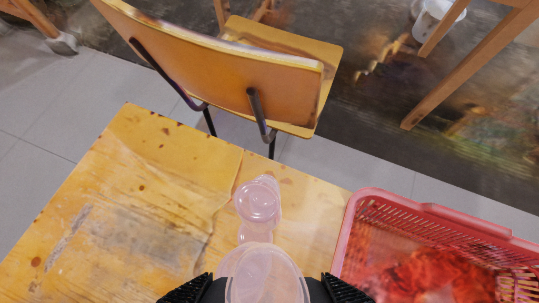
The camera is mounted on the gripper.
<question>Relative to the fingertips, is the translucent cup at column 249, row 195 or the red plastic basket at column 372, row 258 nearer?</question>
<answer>the translucent cup</answer>
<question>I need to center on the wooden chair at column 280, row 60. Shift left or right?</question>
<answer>right</answer>
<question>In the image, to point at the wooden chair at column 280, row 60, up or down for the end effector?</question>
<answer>up</answer>
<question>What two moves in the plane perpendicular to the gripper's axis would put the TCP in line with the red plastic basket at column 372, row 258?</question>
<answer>0.18 m right, then 0.09 m down</answer>
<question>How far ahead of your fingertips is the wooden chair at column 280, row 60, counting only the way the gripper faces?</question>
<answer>0.15 m</answer>
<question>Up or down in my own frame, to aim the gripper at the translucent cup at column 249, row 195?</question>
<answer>up</answer>
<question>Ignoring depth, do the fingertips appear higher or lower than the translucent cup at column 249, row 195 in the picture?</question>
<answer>lower</answer>
